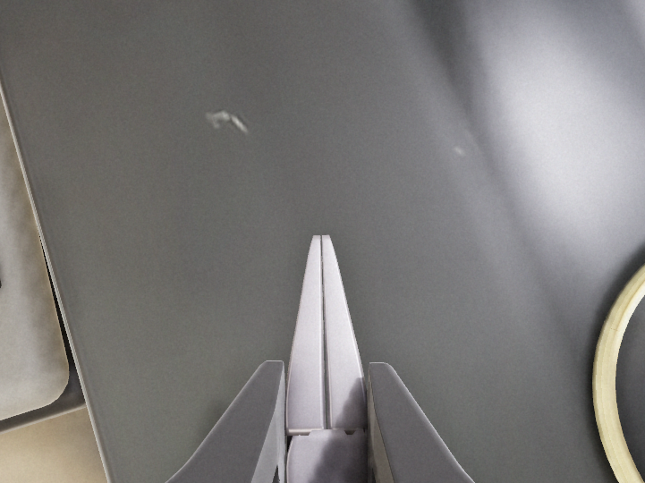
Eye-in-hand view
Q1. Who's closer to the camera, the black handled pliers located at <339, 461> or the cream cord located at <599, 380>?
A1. Comparing the black handled pliers located at <339, 461> with the cream cord located at <599, 380>, the nearer to the camera is the black handled pliers.

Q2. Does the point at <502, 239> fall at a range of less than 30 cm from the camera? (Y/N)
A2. Y.

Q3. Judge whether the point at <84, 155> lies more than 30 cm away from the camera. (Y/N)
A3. N.

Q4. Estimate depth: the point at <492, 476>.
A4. The camera sees the point at <492, 476> at a depth of 16.8 cm.

